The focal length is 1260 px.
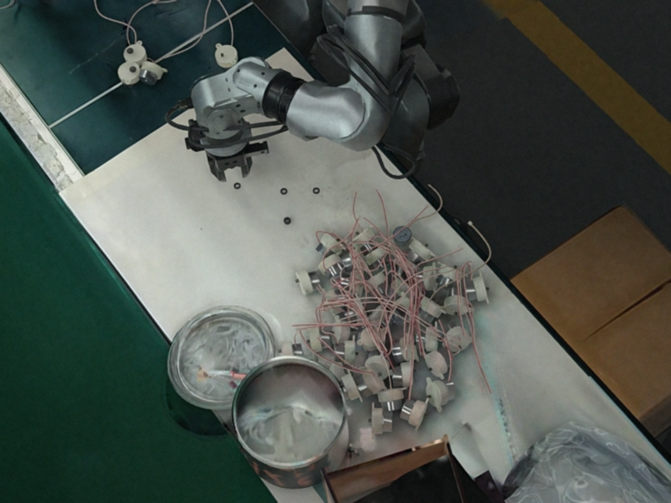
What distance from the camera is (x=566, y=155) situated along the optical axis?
2.533m

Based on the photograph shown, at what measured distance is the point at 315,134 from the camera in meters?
1.422

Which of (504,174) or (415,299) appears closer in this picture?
(415,299)

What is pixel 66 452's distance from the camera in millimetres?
1536

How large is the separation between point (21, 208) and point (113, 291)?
18.5cm

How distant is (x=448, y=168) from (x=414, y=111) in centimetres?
75.6

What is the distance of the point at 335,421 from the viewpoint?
145.1cm

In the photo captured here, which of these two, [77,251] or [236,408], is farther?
[77,251]

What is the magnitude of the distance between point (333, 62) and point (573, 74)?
1.655 ft

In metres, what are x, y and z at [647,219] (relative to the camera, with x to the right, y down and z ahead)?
(0.611, -0.063, 2.459)

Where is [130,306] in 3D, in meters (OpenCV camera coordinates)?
(-0.265, 0.071, 1.622)

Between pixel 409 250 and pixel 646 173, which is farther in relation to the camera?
pixel 646 173

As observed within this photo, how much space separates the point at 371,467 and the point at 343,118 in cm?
39.0

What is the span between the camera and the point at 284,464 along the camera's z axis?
1.407m

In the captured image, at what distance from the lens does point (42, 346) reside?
1602 millimetres

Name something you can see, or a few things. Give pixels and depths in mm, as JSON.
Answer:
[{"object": "metal can", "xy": [281, 414], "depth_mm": 1462}]

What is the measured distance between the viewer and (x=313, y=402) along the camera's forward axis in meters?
1.468

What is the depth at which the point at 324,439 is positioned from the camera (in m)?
1.444
